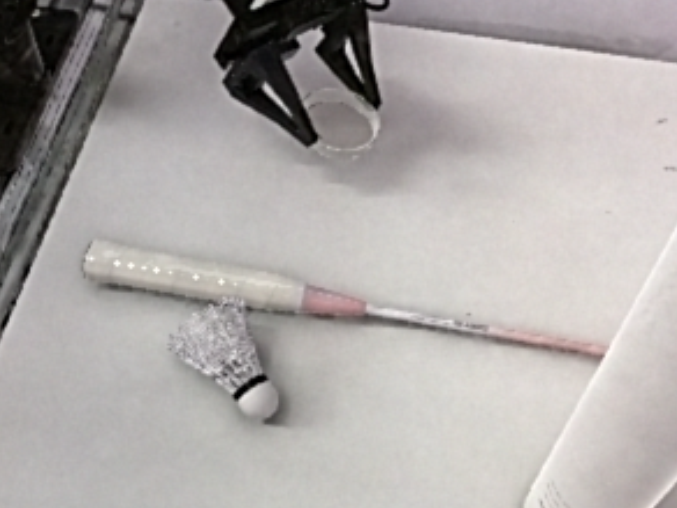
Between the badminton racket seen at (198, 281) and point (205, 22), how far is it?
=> 13.0 inches
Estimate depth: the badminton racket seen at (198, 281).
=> 24.4 inches
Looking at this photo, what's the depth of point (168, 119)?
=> 29.8 inches
